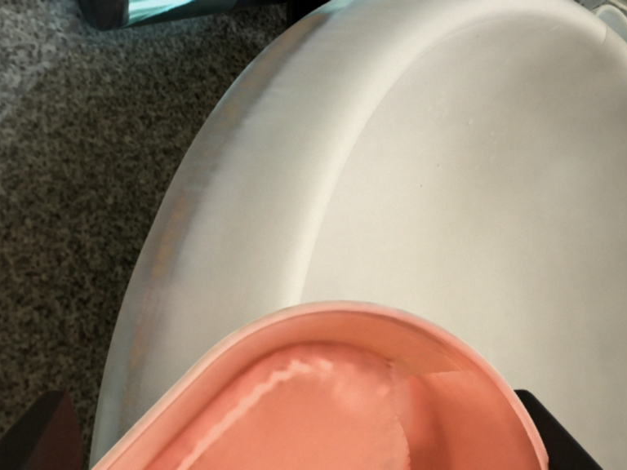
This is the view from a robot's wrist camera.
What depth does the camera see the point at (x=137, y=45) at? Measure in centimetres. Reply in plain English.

Measured from the camera, the point at (x=137, y=45) is 33.2 cm away.

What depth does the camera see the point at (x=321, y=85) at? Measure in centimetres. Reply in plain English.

Measured from the camera, the point at (x=321, y=85) is 20.4 cm away.

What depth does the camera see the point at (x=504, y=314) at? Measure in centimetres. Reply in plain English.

Measured from the camera, the point at (x=504, y=314) is 41.7 cm away.

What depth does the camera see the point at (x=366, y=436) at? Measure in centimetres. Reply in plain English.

Measured from the camera, the point at (x=366, y=436) is 12.8 cm away.

